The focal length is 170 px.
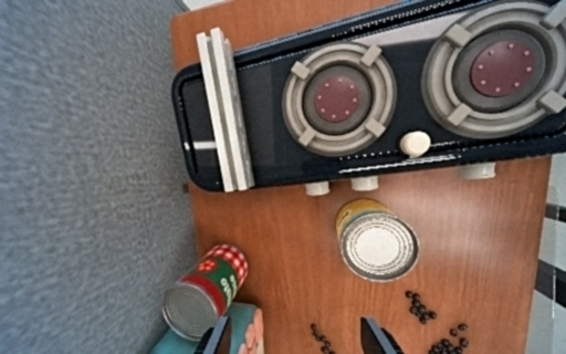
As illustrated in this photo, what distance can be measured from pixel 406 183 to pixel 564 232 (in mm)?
1255

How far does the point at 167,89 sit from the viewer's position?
0.228 m

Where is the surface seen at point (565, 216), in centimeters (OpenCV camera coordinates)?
(104.3, 14.5, 63.9)

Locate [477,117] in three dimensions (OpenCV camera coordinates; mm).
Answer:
(143, -44, 128)

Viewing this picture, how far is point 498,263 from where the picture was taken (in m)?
0.195

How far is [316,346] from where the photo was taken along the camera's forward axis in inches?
9.96

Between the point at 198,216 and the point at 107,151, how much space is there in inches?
5.33

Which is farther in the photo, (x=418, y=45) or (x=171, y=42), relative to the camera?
(x=171, y=42)

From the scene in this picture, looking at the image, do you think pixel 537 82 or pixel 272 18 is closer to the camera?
pixel 537 82

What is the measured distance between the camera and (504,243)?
0.191m

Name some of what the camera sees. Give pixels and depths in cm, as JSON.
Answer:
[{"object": "food can", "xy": [205, 305], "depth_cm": 18.0}, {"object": "grooved bar", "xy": [217, 45], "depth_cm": 14.1}]

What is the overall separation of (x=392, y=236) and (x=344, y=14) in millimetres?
239

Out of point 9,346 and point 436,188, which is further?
point 436,188

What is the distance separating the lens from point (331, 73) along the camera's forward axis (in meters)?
0.144

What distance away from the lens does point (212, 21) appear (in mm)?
219

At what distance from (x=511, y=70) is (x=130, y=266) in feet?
1.178

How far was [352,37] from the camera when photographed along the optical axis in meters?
0.142

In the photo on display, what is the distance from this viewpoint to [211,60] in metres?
0.147
